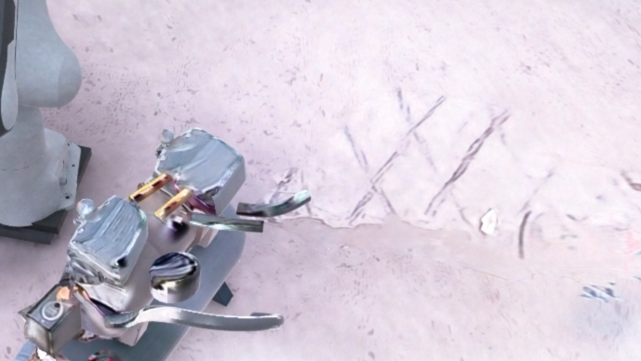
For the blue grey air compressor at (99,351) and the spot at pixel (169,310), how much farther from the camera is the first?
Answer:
0.7 feet
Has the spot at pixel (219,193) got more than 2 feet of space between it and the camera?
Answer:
yes
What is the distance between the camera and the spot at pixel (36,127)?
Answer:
5.1 feet
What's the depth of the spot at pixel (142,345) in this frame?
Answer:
4.7 feet
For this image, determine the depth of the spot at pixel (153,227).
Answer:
4.4 feet
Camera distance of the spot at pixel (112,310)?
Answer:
4.2 feet
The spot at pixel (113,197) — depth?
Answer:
4.3 feet
